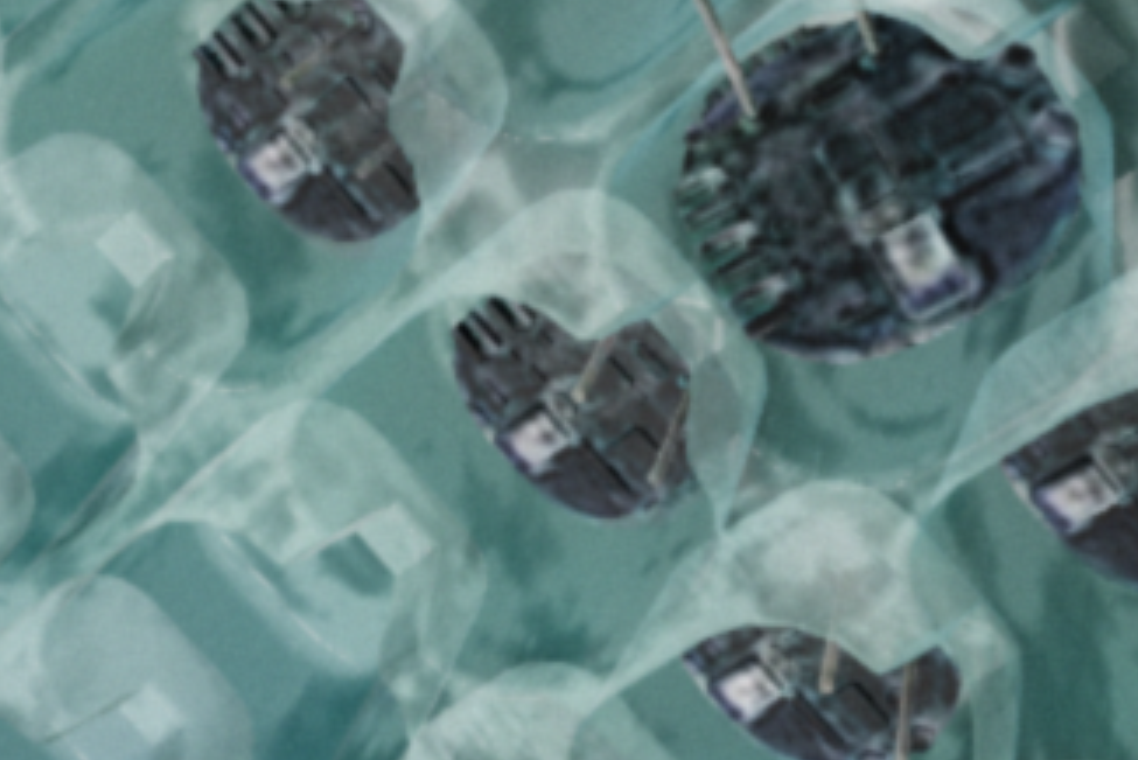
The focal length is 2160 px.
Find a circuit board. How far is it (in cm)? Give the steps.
Position in the image: (873, 194)
Edges: (687, 146), (1067, 236)
Size in the image = √((1067 − 687)² + (236 − 146)²) = 391 px
Actual size ≈ 2.4 cm
Depth = focal length × actual size / size in the image = 2160 × 2.4 / 391 = 13.3 cm
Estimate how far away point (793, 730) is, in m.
0.181
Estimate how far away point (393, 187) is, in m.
0.173
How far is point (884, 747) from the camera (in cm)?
17.8
